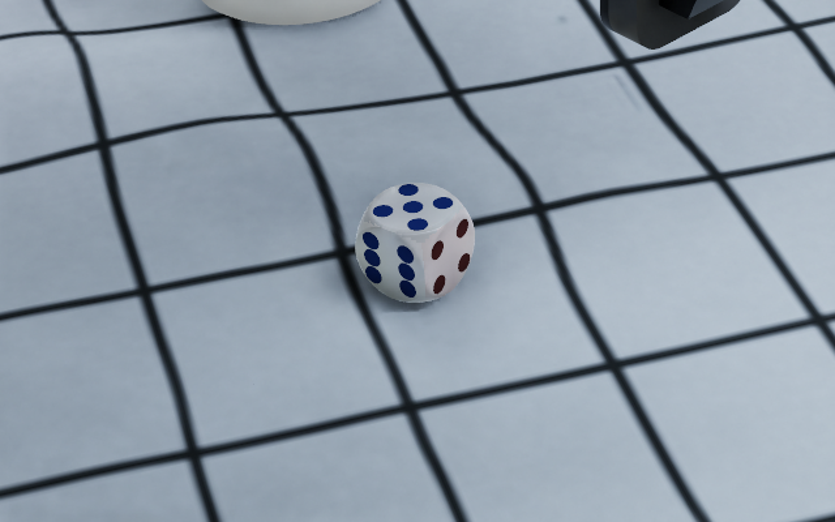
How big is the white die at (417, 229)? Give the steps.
Real size: about 2.2 cm
Endpoints: (403, 301), (426, 184)
Apparent size = sqrt((426 - 403)^2 + (301 - 184)^2) = 119 px
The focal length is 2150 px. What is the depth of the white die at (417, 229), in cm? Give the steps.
Distance = focal length * real size / apparent size = 2150 * 2.2 / 119 = 39.7 cm
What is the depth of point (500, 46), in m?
0.458
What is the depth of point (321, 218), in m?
0.410
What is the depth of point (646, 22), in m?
0.273
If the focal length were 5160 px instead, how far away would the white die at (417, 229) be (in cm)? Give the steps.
Distance = focal length * real size / apparent size = 5160 * 2.2 / 119 = 95.4 cm
